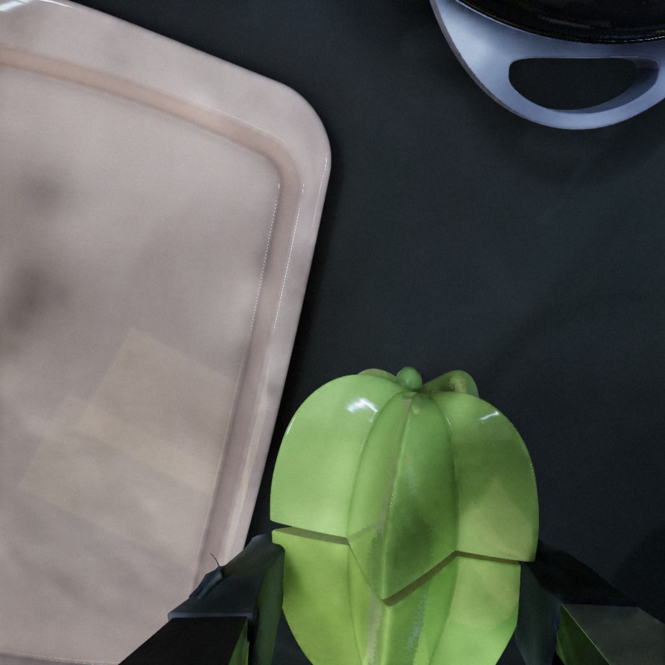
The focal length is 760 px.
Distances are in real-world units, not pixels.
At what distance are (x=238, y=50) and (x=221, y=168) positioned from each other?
30mm

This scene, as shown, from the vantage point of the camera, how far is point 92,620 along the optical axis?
253 mm

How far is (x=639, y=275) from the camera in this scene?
0.709ft

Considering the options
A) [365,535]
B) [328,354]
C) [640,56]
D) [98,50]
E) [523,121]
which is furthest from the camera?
[328,354]

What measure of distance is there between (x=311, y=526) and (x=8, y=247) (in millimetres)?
125

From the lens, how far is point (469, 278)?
216 millimetres

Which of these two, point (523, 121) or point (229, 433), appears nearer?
point (523, 121)

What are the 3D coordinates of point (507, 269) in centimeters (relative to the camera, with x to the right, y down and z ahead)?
(4.9, -1.8, 21.5)

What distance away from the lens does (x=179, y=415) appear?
0.745ft

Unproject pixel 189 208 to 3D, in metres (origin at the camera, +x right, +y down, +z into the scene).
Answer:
(-0.039, -0.033, 0.205)

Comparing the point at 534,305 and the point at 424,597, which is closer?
the point at 424,597

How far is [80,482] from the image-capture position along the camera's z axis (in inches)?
9.24

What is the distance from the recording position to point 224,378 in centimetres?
22.3

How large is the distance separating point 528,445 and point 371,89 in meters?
0.116

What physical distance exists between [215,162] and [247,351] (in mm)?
54

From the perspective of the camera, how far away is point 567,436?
0.234 m

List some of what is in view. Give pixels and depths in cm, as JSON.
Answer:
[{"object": "green toy vegetable", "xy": [362, 463], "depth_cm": 12.9}]

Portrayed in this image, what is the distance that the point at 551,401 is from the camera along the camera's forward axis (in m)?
0.230
